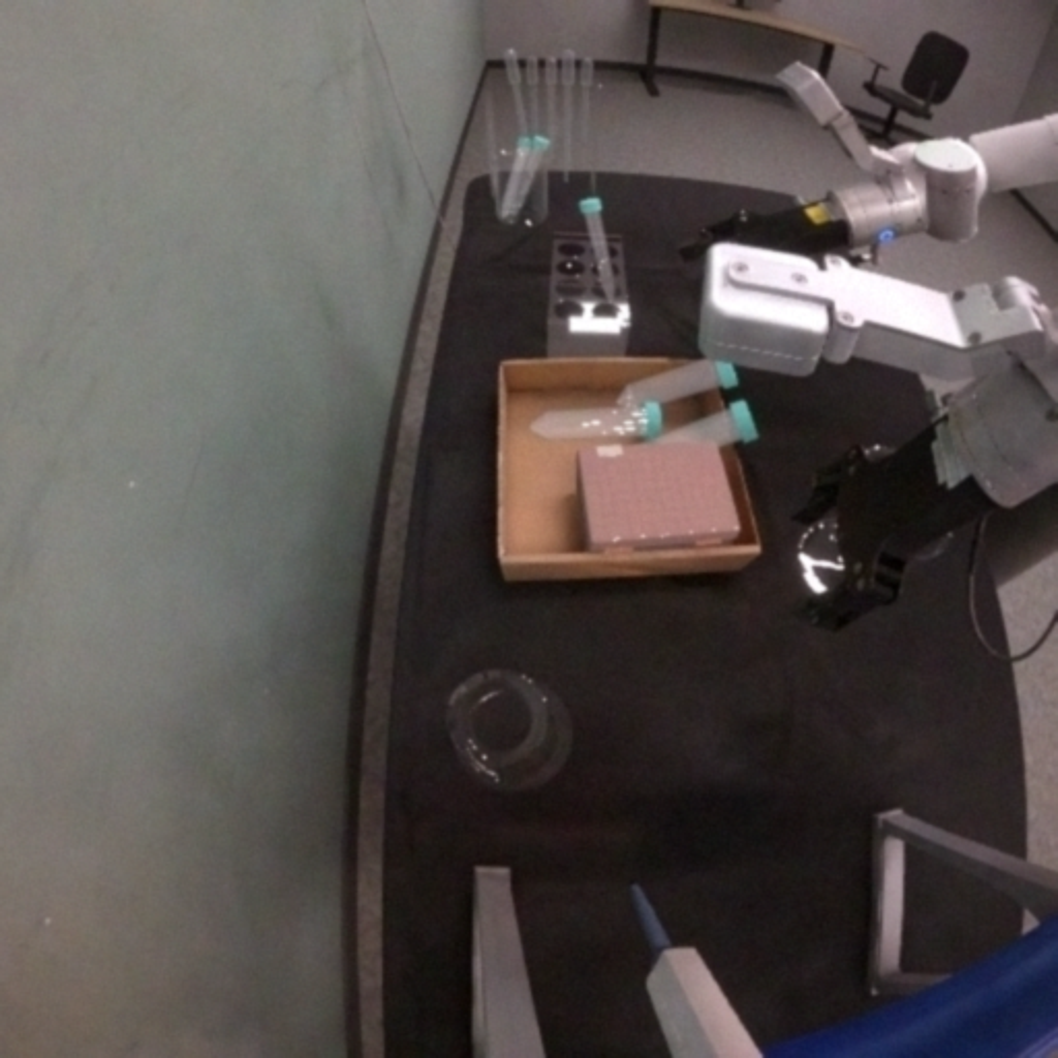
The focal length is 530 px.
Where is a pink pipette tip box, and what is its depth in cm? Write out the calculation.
Position in the image: (682, 501)
Edge pixels: (578, 501), (731, 492)
Apparent size = sqrt((731 - 578)^2 + (501 - 492)^2) = 153 px
Actual size: about 11.9 cm
Distance from the camera = focal length * actual size / apparent size = 530 * 11.9 / 153 = 41.2 cm
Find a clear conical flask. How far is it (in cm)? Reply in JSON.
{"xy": [496, 726], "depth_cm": 30.8}
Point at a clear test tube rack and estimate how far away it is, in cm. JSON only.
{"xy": [589, 323], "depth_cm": 44.4}
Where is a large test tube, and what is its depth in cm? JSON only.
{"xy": [707, 430], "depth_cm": 41.2}
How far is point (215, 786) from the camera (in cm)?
50.6
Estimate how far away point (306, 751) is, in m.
0.784
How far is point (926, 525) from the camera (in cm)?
19.7
